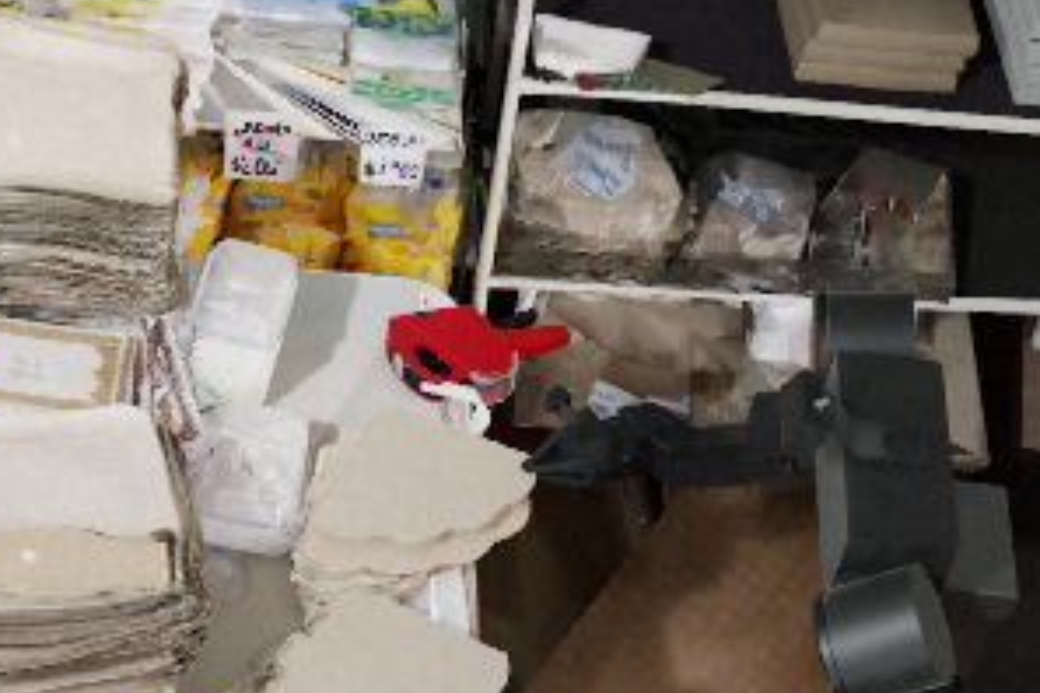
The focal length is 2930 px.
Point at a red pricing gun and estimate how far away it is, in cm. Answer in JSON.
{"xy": [435, 355], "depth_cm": 369.9}
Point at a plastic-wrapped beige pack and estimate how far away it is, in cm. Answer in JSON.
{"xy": [607, 208], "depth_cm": 431.2}
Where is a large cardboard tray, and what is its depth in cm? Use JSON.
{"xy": [29, 481], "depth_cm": 312.0}
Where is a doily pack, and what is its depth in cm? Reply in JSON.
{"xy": [15, 362], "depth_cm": 335.2}
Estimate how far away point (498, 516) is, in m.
3.541
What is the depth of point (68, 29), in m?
3.442
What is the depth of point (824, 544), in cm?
295.3
